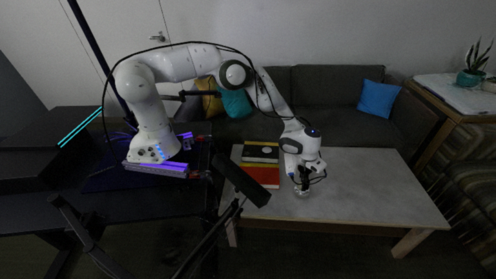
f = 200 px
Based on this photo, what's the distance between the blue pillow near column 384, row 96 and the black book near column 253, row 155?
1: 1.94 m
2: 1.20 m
2: 1.20 m
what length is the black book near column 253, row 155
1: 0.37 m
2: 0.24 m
2: 0.24 m
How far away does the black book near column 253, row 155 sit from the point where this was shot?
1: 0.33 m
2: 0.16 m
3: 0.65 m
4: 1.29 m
4: 1.29 m
